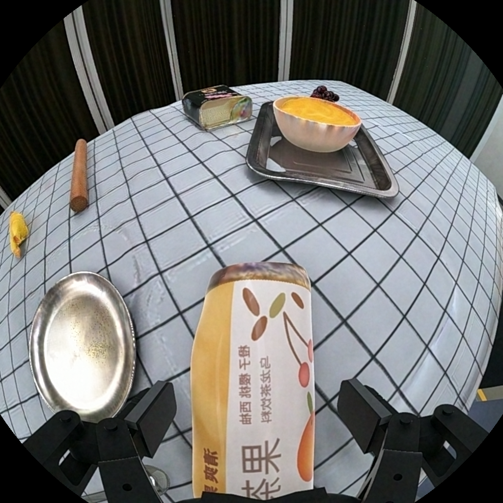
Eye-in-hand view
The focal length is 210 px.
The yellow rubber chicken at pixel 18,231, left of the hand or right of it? left
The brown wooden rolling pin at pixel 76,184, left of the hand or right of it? left
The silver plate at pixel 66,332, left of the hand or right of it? left
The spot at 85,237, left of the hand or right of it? left
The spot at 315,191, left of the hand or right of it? right
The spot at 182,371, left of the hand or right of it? left
